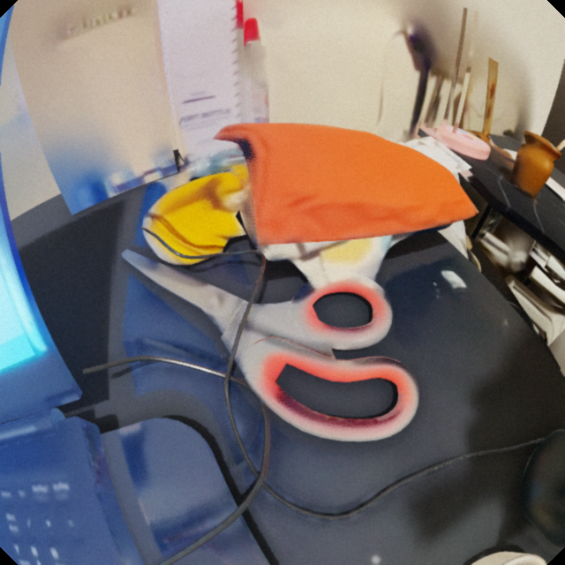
Quick one: pixel (316, 176) nearer the lens than pixel (209, 250)? True or false?
true
Okay, pixel (306, 154) versus pixel (94, 442): which one's closer to the camera?
pixel (94, 442)
Distance, pixel (316, 176) to pixel (94, 442) (cm)? Digits only.
19.4
